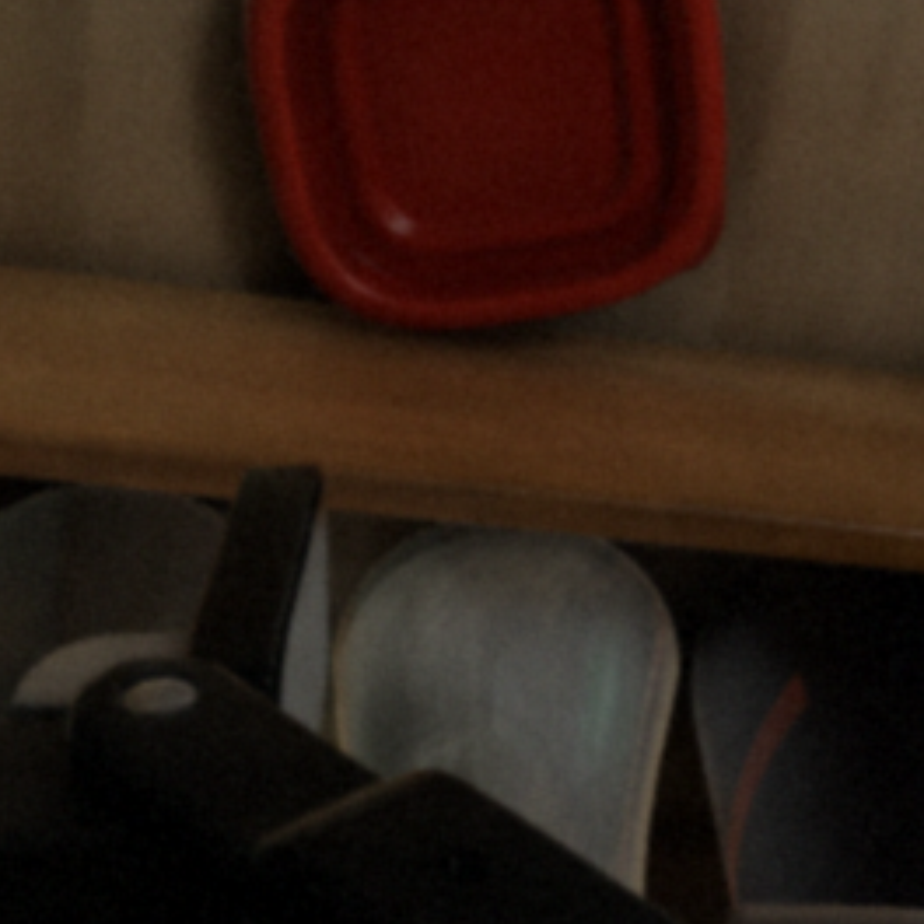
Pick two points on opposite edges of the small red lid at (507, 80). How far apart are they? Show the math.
True size ~ 6.6 cm
Edges: (256, 117), (720, 50)
Size in pixels = sqrt((720 - 256)**2 + (117 - 50)**2) = 469 px
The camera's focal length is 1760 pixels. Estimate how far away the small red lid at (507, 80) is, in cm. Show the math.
Distance = focal length * true size / size in pixels = 1760 * 6.6 / 469 = 24.8 cm
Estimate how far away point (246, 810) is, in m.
0.101
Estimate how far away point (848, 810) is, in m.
0.233
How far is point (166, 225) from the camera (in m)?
0.268
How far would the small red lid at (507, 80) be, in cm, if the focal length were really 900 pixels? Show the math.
Distance = focal length * true size / size in pixels = 900 * 6.6 / 469 = 12.7 cm
